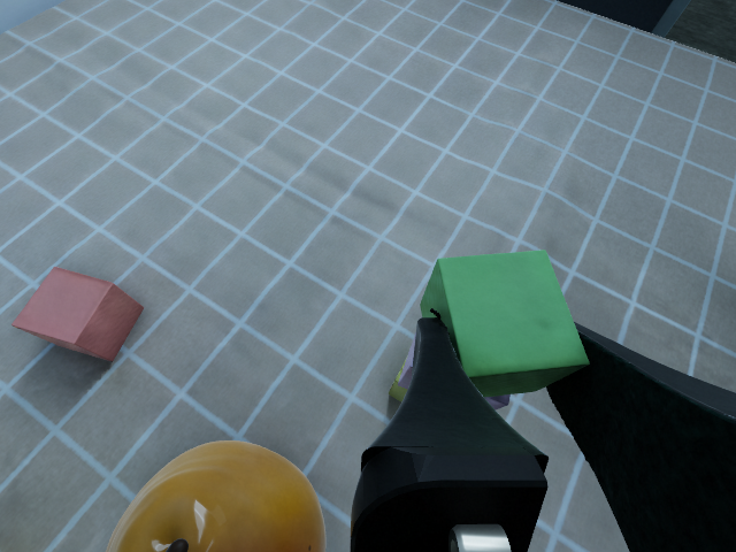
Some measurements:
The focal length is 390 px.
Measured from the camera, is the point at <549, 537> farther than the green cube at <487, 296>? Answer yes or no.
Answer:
yes
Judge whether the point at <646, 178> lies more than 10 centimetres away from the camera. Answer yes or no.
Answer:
yes
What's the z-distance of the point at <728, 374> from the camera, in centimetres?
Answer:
22.4
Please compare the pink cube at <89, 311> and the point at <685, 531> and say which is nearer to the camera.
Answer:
point at <685, 531>
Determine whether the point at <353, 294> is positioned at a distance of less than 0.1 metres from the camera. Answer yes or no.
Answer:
no
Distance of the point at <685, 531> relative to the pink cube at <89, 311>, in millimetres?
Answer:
231
